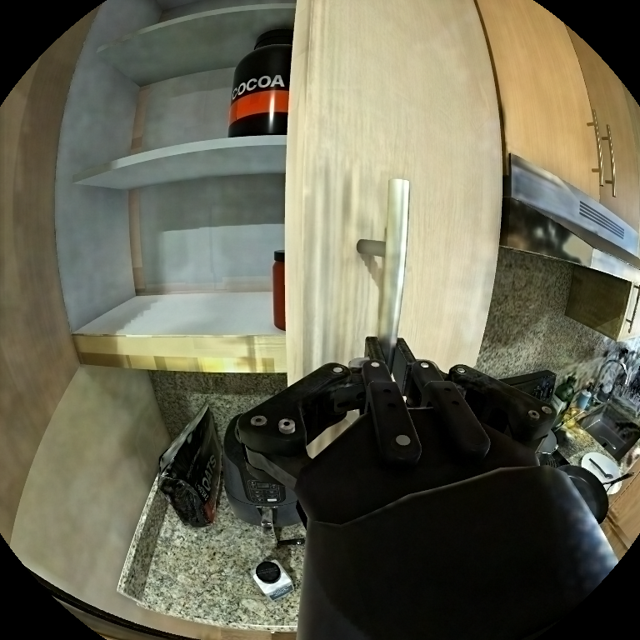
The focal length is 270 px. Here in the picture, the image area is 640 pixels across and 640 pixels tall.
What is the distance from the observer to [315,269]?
0.141 m

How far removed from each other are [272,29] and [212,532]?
1.296 m

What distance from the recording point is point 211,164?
1.399ft

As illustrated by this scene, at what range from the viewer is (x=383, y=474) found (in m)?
0.064

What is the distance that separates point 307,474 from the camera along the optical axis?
65mm

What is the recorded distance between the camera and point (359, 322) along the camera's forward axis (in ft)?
0.583

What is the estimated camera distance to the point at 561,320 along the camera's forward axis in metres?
0.802

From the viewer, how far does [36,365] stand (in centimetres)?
22.0

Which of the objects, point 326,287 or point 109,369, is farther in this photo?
point 109,369

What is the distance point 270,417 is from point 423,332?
201mm

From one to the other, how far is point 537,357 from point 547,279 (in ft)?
1.119

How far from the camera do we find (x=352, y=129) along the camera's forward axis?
0.128 metres

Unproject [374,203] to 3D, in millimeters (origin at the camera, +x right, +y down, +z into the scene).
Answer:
(35, -74, 156)

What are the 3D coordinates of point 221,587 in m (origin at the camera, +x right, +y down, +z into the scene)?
(-0.262, 0.709, 0.410)

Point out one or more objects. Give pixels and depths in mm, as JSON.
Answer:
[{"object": "air fryer", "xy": [284, 515], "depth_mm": 582}, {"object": "white bottle", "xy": [276, 588], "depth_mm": 366}, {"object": "black bag", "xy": [194, 445], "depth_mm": 604}]

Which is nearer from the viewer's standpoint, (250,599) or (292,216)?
(292,216)

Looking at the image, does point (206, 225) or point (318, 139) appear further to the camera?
point (206, 225)

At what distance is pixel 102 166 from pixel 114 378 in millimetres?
496
